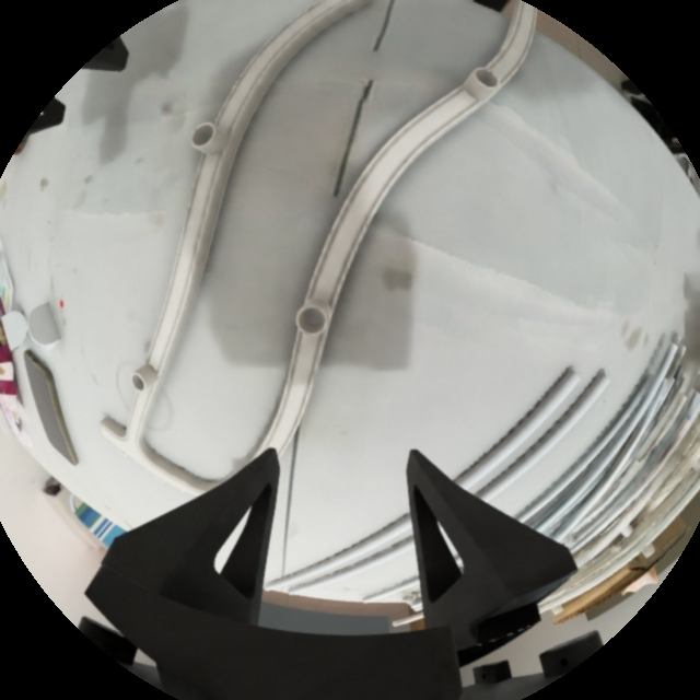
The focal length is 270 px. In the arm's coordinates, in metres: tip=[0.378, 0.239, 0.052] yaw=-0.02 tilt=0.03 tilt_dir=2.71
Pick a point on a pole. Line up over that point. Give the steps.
Pole: at (611, 432)
Spot straight below the gripper: (347, 393)
Gap right in the picture ≈ 0.254 m
Gap up in the picture ≈ -0.049 m
Picture right, in the arm's axes = (cos(yaw), sin(yaw)) = (cos(-0.02), sin(-0.02)) = (1.000, -0.020)
Picture up, in the arm's axes = (-sin(yaw), cos(yaw)) = (0.020, 1.000)
Move = gap right × picture right + gap up × picture up = 0.254 × (1.000, -0.020) + (-0.049) × (0.020, 1.000) = (0.253, -0.054) m
New position = tip + move = (0.378, 0.239) + (0.253, -0.054) = (0.631, 0.185) m
Length of the move = √(0.253² + (-0.054)²) = 0.259 m
Already lined up (within 0.02 m)? 0.259 ≥ 0.02, so no
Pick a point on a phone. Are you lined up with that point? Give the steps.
Phone: at (57, 423)
Spot straight below the gripper: (347, 393)
Gap right in the picture ≈ -0.372 m
Gap up in the picture ≈ -0.075 m
Picture right, in the arm's axes = (cos(yaw), sin(yaw)) = (cos(-0.02), sin(-0.02)) = (1.000, -0.020)
Picture up, in the arm's axes = (-sin(yaw), cos(yaw)) = (0.020, 1.000)
Move = gap right × picture right + gap up × picture up = -0.372 × (1.000, -0.020) + (-0.075) × (0.020, 1.000) = (-0.373, -0.068) m
New position = tip + move = (0.378, 0.239) + (-0.373, -0.068) = (0.005, 0.171) m
Length of the move = √((-0.373)² + (-0.068)²) = 0.379 m
Lined up (within 0.02 m)? 0.379 ≥ 0.02, so no
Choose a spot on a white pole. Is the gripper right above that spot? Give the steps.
White pole: at (594, 393)
Spot straight below the gripper: (347, 393)
Gap right in the picture ≈ 0.191 m
Gap up in the picture ≈ 0.000 m
Picture right, in the arm's axes = (cos(yaw), sin(yaw)) = (cos(-0.02), sin(-0.02)) = (1.000, -0.020)
Picture up, in the arm's axes = (-sin(yaw), cos(yaw)) = (0.020, 1.000)
Move = gap right × picture right + gap up × picture up = 0.191 × (1.000, -0.020) + 0.000 × (0.020, 1.000) = (0.191, -0.004) m
New position = tip + move = (0.378, 0.239) + (0.191, -0.004) = (0.569, 0.235) m
Length of the move = √(0.191² + (-0.004)²) = 0.191 m
Lined up (within 0.02 m)? 0.191 ≥ 0.02, so no
